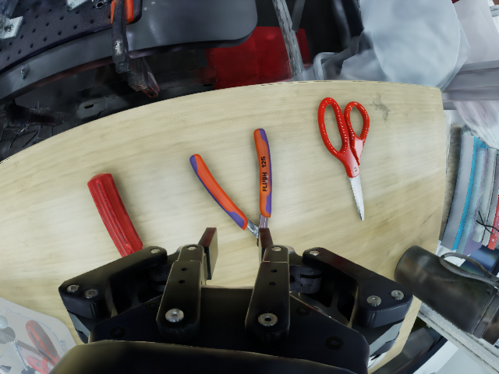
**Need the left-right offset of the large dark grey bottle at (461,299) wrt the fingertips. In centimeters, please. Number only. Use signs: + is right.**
+30.4

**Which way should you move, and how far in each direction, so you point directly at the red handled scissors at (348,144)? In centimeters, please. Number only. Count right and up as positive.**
(+12.0, +7.4)

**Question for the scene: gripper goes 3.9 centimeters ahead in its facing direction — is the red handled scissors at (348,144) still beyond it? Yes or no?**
yes

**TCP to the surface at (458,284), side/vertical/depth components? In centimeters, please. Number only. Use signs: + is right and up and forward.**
(+31.0, -10.8, +2.7)

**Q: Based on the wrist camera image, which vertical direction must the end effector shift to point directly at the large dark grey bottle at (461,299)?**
down

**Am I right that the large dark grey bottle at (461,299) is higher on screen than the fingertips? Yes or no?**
no

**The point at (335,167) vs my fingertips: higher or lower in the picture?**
higher

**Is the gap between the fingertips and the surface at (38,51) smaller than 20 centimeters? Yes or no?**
no

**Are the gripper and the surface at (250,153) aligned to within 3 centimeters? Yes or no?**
no

